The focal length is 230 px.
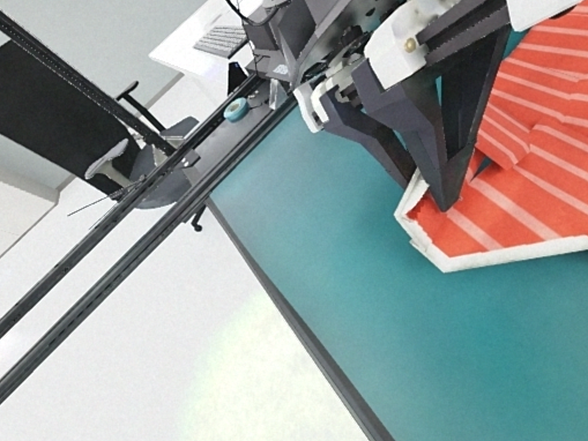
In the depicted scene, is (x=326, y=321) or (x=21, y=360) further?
(x=21, y=360)

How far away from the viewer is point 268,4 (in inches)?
13.37

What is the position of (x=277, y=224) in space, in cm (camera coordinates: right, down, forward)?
(-1.5, 0.5, 27.3)

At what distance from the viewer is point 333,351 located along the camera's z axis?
176 mm

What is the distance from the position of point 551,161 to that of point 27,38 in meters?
0.57

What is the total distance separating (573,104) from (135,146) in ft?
6.56

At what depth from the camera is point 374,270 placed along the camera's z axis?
188 mm

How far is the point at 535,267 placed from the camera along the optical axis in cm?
13.2

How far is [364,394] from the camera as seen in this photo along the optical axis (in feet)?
0.50

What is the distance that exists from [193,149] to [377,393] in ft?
1.61

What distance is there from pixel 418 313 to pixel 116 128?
6.253 feet

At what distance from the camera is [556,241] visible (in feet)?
0.37

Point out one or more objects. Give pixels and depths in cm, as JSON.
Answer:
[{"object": "keyboard", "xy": [215, 43], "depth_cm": 83.8}, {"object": "bracket", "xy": [276, 88], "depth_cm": 35.0}]

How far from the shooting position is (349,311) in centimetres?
18.4

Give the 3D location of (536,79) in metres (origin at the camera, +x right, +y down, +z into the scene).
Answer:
(0.212, -0.123, 0.175)

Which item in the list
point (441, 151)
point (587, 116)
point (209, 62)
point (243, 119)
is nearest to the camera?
point (441, 151)

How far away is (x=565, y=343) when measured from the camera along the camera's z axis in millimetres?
111

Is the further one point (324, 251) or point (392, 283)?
point (324, 251)
